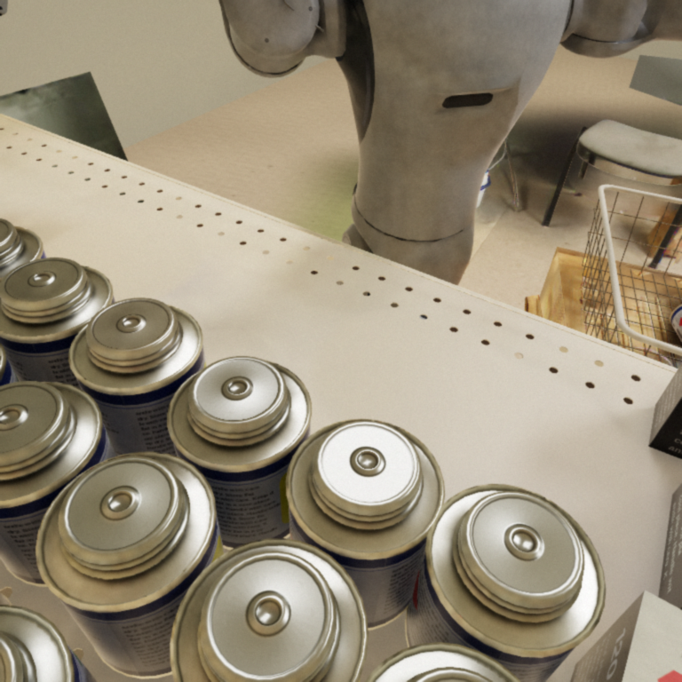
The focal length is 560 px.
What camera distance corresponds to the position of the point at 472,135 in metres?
0.82

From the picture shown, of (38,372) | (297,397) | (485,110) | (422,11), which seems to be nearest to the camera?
(297,397)

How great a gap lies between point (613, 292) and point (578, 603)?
0.72m

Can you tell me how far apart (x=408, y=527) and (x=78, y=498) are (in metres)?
0.13

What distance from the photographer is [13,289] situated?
0.31 m

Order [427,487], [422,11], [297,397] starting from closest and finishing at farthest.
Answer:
[427,487] → [297,397] → [422,11]

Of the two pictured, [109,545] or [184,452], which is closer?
[109,545]

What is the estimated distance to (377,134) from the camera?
0.83 metres

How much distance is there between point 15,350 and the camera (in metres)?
0.31

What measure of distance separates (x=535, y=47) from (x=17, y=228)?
0.65 m

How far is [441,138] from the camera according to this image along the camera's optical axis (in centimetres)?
81.4

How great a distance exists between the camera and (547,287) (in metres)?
1.31

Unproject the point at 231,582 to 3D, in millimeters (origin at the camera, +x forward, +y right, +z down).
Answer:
(194, -38, 83)

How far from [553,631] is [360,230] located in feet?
2.90

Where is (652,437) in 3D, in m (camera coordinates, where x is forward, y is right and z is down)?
(0.356, 0.197, 0.061)

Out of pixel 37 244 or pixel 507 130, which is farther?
pixel 507 130

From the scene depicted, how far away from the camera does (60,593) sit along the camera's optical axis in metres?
0.20

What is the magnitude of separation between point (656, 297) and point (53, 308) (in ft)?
3.87

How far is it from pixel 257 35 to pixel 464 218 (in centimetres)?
45.7

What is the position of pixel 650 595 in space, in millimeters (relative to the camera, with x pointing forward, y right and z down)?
(206, 114, 93)

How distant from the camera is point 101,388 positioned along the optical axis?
0.28m

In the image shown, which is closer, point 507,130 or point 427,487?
point 427,487

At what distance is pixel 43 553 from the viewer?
0.21 metres
